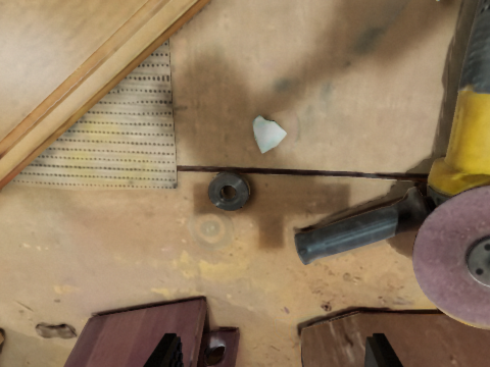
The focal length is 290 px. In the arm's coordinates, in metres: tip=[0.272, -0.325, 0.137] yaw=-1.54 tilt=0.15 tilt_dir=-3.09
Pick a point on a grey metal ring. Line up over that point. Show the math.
Grey metal ring: pixel (241, 190)
Spot straight below the gripper: (278, 191)
Error right in the image ~ -0.036 m
Error up in the image ~ 0.005 m
Image right, in the arm's axes = (cos(yaw), sin(yaw)) = (cos(-1.54), sin(-1.54)) = (0.031, -1.000)
Image up, in the arm's axes = (-sin(yaw), cos(yaw)) = (1.000, 0.031)
Move = error right * image right + error up * image up = -0.036 * (0.031, -1.000) + 0.005 * (1.000, 0.031) = (0.004, 0.036) m
New position = tip + move = (0.272, -0.325) + (0.004, 0.036) = (0.276, -0.289) m
Distance to move = sqrt(0.004**2 + 0.036**2) = 0.036 m
Lined up before moving (within 0.02 m)? 0.036 >= 0.02, so no
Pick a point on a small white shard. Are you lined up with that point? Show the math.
Small white shard: pixel (273, 133)
Spot straight below the gripper: (278, 191)
Error right in the image ~ -0.005 m
Error up in the image ~ 0.060 m
Image right, in the arm's axes = (cos(yaw), sin(yaw)) = (cos(-1.54), sin(-1.54)) = (0.031, -1.000)
Image up, in the arm's axes = (-sin(yaw), cos(yaw)) = (1.000, 0.031)
Move = error right * image right + error up * image up = -0.005 * (0.031, -1.000) + 0.060 * (1.000, 0.031) = (0.060, 0.007) m
New position = tip + move = (0.272, -0.325) + (0.060, 0.007) = (0.332, -0.318) m
Distance to move = sqrt(0.060**2 + 0.007**2) = 0.060 m
Lined up (within 0.02 m)? 0.060 >= 0.02, so no
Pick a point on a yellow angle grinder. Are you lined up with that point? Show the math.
Yellow angle grinder: pixel (482, 212)
Spot straight below the gripper: (278, 191)
Error right in the image ~ 0.144 m
Error up in the image ~ 0.021 m (measured in the arm's xy plane; from this camera angle, the point appears below the landing spot)
Image right, in the arm's axes = (cos(yaw), sin(yaw)) = (cos(-1.54), sin(-1.54)) = (0.031, -1.000)
Image up, in the arm's axes = (-sin(yaw), cos(yaw)) = (1.000, 0.031)
Move = error right * image right + error up * image up = 0.144 * (0.031, -1.000) + 0.021 * (1.000, 0.031) = (0.025, -0.143) m
New position = tip + move = (0.272, -0.325) + (0.025, -0.143) = (0.297, -0.468) m
Distance to move = sqrt(0.025**2 + (-0.143)**2) = 0.145 m
Lined up (within 0.02 m)? 0.145 >= 0.02, so no
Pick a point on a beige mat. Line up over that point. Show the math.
Beige mat: pixel (134, 137)
Spot straight below the gripper: (278, 191)
Error right in the image ~ -0.135 m
Error up in the image ~ 0.055 m
Image right, in the arm's axes = (cos(yaw), sin(yaw)) = (cos(-1.54), sin(-1.54)) = (0.031, -1.000)
Image up, in the arm's axes = (-sin(yaw), cos(yaw)) = (1.000, 0.031)
Move = error right * image right + error up * image up = -0.135 * (0.031, -1.000) + 0.055 * (1.000, 0.031) = (0.051, 0.137) m
New position = tip + move = (0.272, -0.325) + (0.051, 0.137) = (0.323, -0.188) m
Distance to move = sqrt(0.051**2 + 0.137**2) = 0.146 m
Lined up before moving (within 0.02 m)? 0.146 >= 0.02, so no
